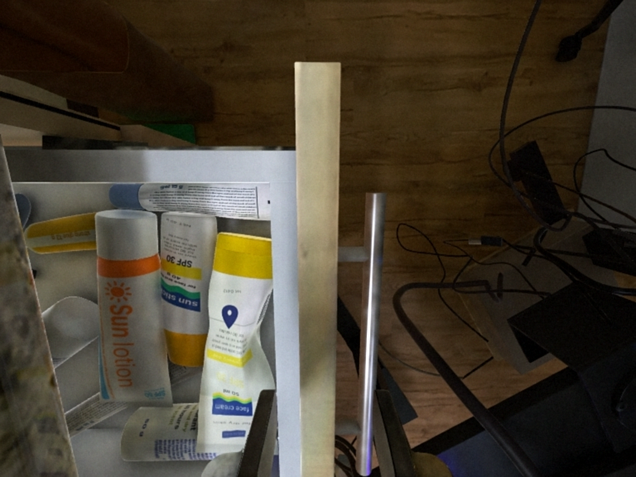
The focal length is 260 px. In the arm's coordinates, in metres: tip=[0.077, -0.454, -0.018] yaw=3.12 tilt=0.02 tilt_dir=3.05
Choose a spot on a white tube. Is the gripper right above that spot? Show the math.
White tube: pixel (140, 308)
Going straight down, the gripper lands at: (324, 393)
Error right in the image ≈ -0.122 m
Error up in the image ≈ 0.018 m
Image right, in the arm's axes = (cos(yaw), sin(yaw)) = (cos(3.12), sin(3.12)) = (-1.000, 0.022)
Image up, in the arm's axes = (-sin(yaw), cos(yaw)) = (-0.022, -1.000)
Move = error right × image right + error up × image up = -0.122 × (-1.000, 0.022) + 0.018 × (-0.022, -1.000) = (0.122, -0.021) m
New position = tip + move = (0.077, -0.454) + (0.122, -0.021) = (0.199, -0.475) m
Distance to move = √(0.122² + (-0.021)²) = 0.124 m
Lined up (within 0.02 m)? 0.124 ≥ 0.02, so no
